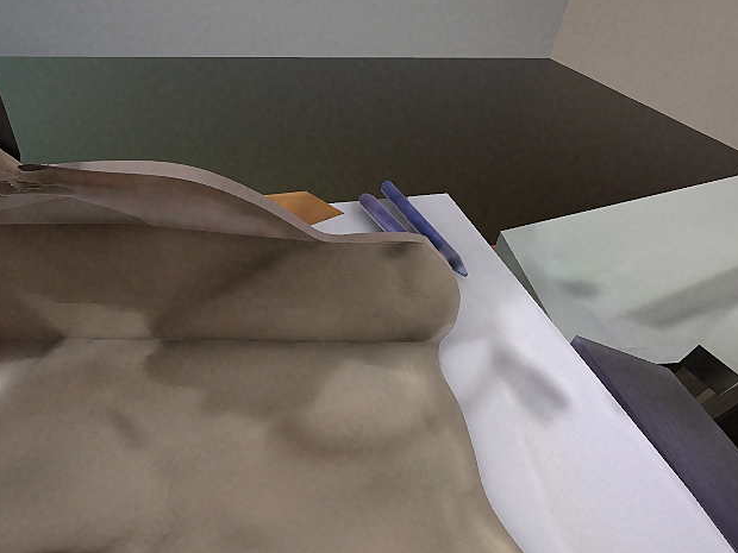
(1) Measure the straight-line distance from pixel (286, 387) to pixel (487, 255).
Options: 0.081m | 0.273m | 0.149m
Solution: 0.149m
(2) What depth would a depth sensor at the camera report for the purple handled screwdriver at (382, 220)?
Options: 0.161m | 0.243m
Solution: 0.243m
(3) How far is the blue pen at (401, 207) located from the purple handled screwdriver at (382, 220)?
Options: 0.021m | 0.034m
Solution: 0.021m
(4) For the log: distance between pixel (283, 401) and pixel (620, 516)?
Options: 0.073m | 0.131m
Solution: 0.131m
